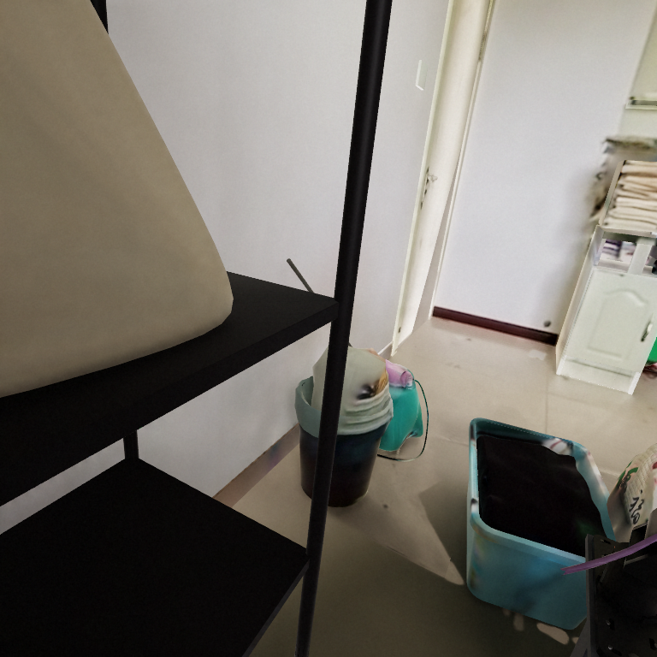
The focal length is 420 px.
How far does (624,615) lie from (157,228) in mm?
666

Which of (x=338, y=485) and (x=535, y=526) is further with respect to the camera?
(x=338, y=485)

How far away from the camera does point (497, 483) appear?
105.2 cm

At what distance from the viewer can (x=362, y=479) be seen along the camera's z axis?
1.23m

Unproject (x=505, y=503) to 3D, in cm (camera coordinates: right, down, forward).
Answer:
(41.4, 41.0, 98.6)

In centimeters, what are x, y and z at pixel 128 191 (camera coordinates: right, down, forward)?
(-9.2, -6.3, 19.4)

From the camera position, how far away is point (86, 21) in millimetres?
170

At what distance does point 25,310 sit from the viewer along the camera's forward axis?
176 mm

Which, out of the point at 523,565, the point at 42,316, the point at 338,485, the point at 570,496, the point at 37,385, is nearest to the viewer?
the point at 42,316

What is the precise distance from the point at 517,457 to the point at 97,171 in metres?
1.25

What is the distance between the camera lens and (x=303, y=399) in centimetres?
118.4

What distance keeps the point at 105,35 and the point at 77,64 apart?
0.04 metres

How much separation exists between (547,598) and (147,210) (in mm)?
1136

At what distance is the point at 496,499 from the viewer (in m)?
0.99

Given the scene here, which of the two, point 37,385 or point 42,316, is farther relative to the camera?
point 37,385

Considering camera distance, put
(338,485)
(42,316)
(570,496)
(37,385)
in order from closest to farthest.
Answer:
(42,316) → (37,385) → (570,496) → (338,485)

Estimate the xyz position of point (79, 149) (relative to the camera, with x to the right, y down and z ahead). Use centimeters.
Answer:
(-9.9, -7.2, 16.8)

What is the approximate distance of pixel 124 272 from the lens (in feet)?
0.69

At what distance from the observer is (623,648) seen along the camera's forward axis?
471mm

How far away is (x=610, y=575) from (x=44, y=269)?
67.3 cm

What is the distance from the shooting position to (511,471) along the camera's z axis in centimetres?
110.7

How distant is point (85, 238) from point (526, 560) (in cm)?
104.6
